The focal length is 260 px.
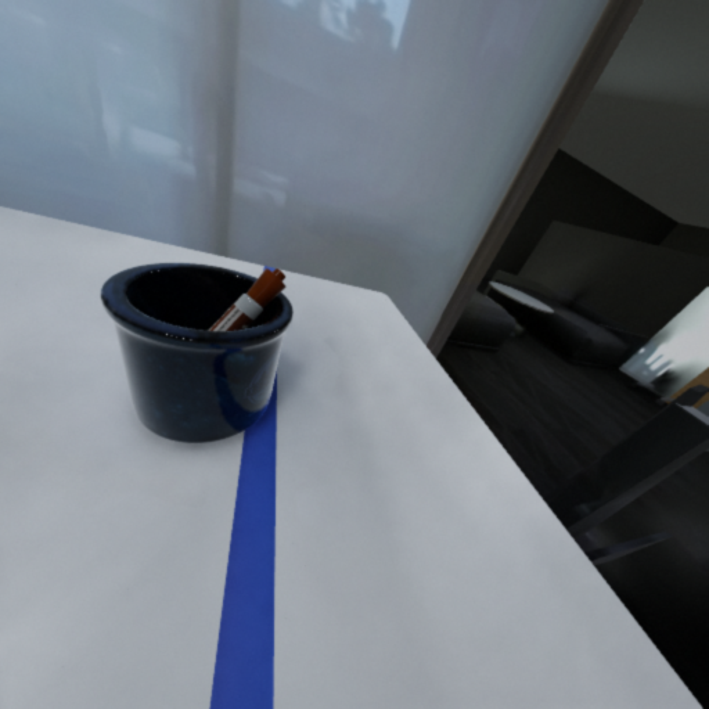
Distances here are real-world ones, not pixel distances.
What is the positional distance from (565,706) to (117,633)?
0.216m

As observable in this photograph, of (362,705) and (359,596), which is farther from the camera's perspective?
(359,596)

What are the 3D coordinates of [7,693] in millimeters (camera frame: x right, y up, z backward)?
(-121, -118, -92)

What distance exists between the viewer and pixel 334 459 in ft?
0.684

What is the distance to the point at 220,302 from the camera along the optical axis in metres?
0.216

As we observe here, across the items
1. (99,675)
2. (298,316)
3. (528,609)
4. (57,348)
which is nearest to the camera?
(99,675)

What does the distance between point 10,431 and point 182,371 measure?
11.6cm

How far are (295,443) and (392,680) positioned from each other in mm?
134

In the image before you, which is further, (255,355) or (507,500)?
(507,500)

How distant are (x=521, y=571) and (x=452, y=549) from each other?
0.052m

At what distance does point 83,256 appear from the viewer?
333 mm

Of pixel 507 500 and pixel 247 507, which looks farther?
pixel 507 500

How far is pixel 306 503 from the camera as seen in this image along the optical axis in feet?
0.573

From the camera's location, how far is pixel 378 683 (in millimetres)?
121

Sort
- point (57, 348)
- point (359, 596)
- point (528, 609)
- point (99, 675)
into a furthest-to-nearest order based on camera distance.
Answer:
point (57, 348), point (528, 609), point (359, 596), point (99, 675)

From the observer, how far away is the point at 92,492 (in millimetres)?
144

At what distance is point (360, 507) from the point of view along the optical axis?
0.184 m

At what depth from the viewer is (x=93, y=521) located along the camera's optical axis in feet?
0.443

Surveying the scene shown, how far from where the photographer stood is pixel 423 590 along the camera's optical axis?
155 mm

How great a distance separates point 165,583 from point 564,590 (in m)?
0.246

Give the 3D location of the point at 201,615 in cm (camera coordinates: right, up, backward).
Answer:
(-7.0, -11.9, -12.1)

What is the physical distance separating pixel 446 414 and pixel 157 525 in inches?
10.43

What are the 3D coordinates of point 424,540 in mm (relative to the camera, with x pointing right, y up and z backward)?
(47, -126, -179)
